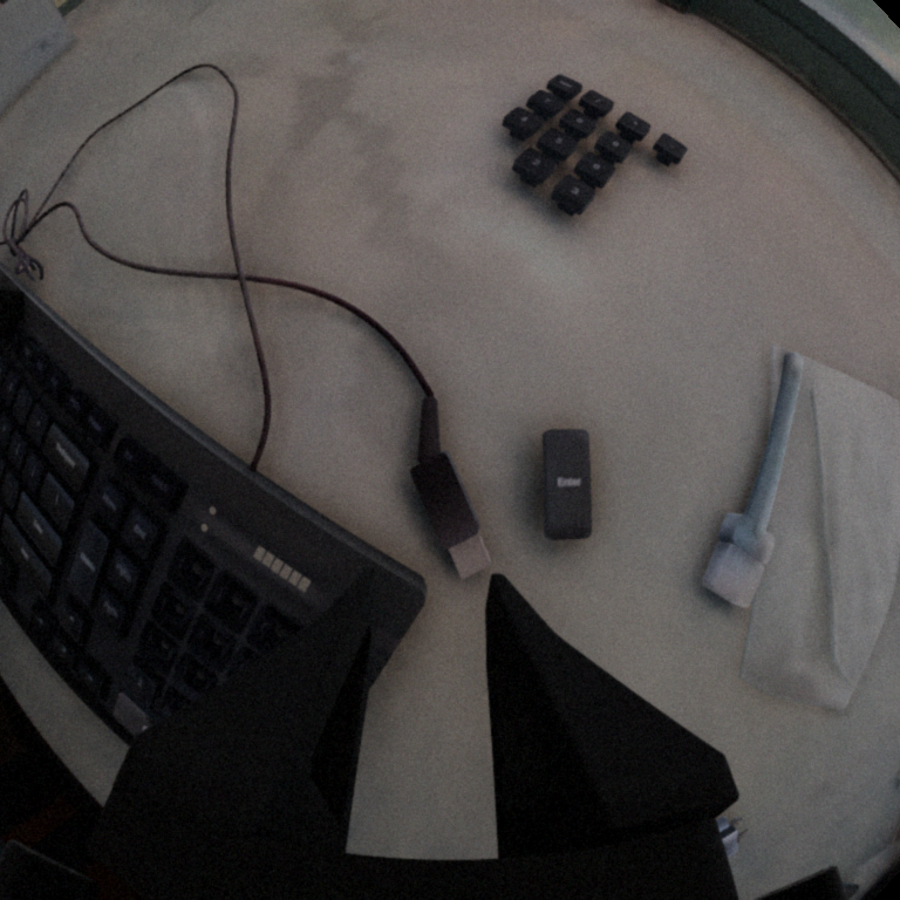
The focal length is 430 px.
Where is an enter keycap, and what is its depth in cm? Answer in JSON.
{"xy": [570, 465], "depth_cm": 14.1}
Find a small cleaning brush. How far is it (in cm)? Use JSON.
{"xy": [722, 575], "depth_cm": 13.7}
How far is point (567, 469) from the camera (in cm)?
14.0
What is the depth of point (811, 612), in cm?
13.7
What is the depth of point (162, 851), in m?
0.024
